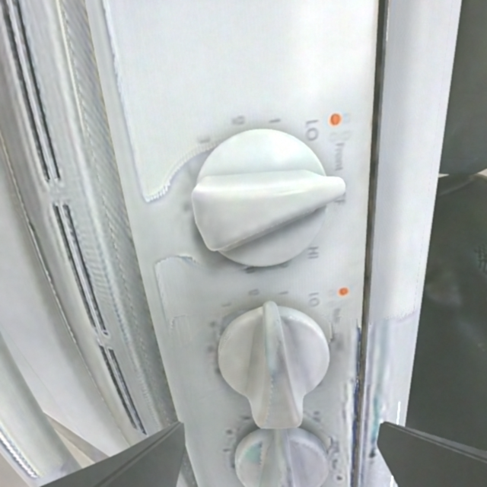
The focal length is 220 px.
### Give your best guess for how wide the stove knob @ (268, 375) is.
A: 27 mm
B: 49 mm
B: 49 mm

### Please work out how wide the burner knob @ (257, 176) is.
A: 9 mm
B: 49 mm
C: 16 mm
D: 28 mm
B: 49 mm

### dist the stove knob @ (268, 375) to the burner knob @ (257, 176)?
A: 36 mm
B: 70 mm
B: 70 mm

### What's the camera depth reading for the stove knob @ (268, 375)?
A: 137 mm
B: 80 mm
B: 80 mm

